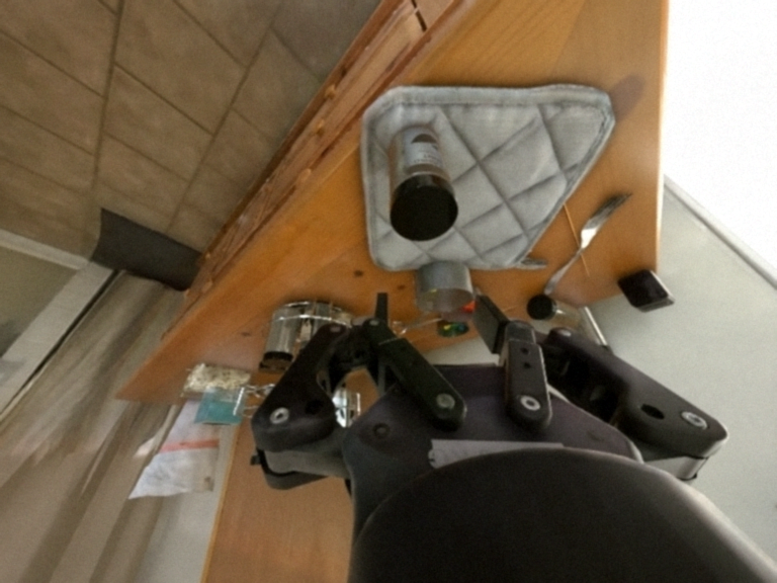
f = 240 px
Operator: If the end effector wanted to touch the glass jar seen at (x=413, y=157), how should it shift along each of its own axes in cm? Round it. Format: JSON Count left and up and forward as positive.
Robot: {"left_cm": 1, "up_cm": 10, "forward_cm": 3}
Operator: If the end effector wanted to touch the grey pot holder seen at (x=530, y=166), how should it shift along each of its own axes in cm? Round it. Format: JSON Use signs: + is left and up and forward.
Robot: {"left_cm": -10, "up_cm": 9, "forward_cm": 9}
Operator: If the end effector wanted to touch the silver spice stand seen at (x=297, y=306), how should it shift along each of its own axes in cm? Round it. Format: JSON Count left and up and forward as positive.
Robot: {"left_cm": 19, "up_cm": -11, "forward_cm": 23}
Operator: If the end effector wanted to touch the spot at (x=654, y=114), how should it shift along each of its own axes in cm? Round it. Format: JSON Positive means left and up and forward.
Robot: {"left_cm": -19, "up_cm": 13, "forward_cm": 9}
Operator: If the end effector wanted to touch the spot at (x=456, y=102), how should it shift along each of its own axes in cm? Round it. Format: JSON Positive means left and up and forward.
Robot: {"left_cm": -2, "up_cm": 14, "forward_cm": 7}
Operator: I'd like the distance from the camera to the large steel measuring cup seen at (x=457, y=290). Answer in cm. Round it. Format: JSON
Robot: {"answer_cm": 38}
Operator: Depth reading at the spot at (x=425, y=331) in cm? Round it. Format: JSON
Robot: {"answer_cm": 54}
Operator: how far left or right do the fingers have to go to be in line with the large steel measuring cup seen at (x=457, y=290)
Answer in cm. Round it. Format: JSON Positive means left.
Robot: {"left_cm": -8}
